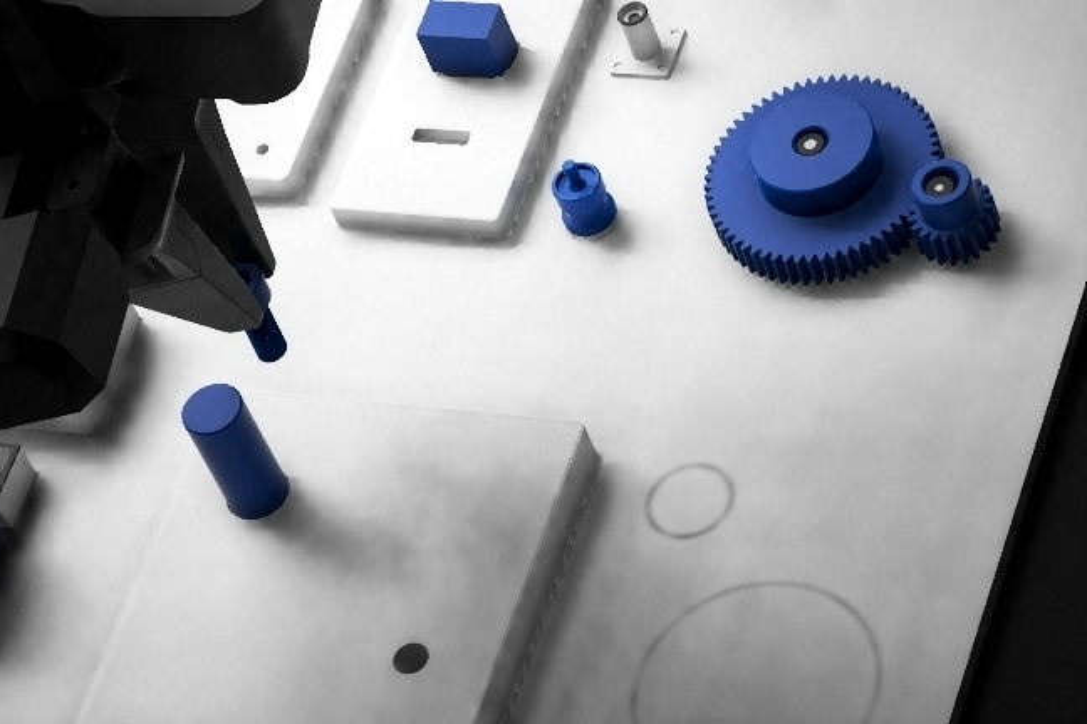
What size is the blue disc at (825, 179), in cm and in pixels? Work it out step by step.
True size ≈ 6.2 cm
Edges: (711, 218), (940, 141)
Size in the image = √((940 − 711)² + (218 − 141)²) = 242 px
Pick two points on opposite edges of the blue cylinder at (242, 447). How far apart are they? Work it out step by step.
True size ≈ 1.6 cm
Edges: (206, 467), (263, 436)
Size in the image = √((263 − 206)² + (467 − 436)²) = 65 px
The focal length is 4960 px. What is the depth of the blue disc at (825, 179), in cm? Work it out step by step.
Distance = focal length × true size / size in the image = 4960 × 6.2 / 242 = 127.1 cm
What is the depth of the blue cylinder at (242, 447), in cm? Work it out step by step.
Distance = focal length × true size / size in the image = 4960 × 1.6 / 65 = 122.1 cm
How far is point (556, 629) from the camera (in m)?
1.224
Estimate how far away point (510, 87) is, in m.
1.329
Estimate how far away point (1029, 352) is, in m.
1.233
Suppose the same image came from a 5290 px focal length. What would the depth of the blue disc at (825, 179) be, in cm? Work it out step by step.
Distance = focal length × true size / size in the image = 5290 × 6.2 / 242 = 135.5 cm
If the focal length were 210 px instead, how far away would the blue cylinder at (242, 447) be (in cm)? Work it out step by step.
Distance = focal length × true size / size in the image = 210 × 1.6 / 65 = 5.2 cm
